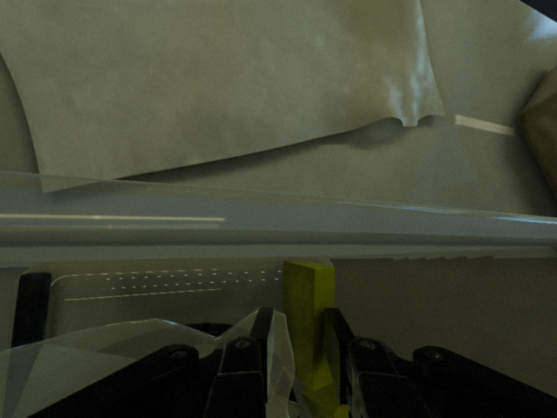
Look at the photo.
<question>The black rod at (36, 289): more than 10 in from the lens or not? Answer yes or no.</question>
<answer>No</answer>
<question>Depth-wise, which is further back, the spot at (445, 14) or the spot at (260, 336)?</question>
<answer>the spot at (445, 14)</answer>
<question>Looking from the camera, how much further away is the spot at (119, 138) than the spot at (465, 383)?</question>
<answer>Something like 2.4 in.</answer>
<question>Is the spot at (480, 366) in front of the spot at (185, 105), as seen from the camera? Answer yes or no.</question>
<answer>Yes</answer>
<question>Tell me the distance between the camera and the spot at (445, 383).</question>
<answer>Roughly 2.6 in from the viewpoint.</answer>
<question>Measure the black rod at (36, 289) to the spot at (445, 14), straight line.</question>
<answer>It comes to 13.7 in.</answer>
